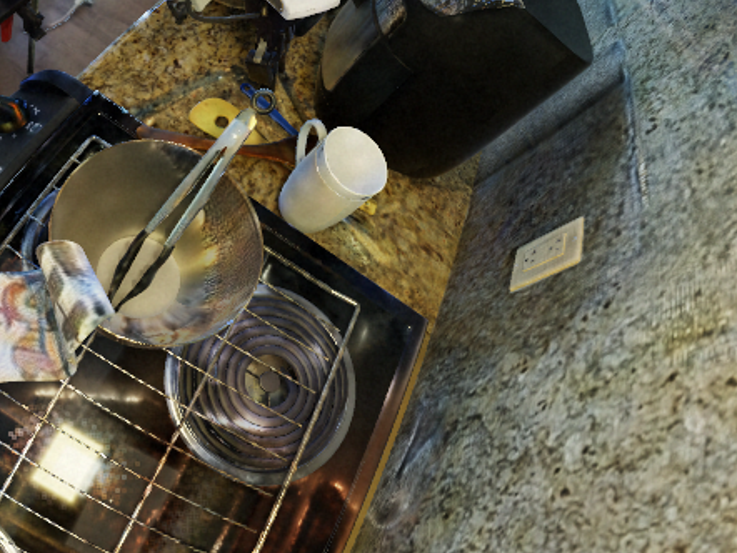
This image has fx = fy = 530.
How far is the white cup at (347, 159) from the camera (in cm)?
64.3
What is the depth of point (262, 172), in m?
0.721
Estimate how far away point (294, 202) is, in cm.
65.7
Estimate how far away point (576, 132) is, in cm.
69.3
